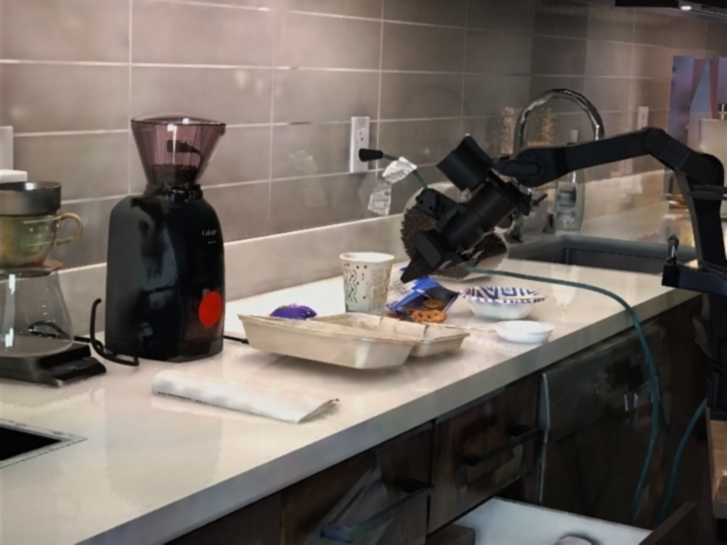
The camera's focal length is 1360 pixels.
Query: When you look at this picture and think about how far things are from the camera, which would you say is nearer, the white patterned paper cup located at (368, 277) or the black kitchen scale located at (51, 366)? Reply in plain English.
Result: The black kitchen scale is nearer the lens.
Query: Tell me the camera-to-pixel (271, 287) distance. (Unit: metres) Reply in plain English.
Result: Its depth is about 2.52 metres.
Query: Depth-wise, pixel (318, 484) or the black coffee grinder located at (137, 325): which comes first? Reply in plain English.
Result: Pixel (318, 484) sits closer.
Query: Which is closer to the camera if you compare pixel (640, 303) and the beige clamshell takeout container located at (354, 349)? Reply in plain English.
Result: the beige clamshell takeout container located at (354, 349)
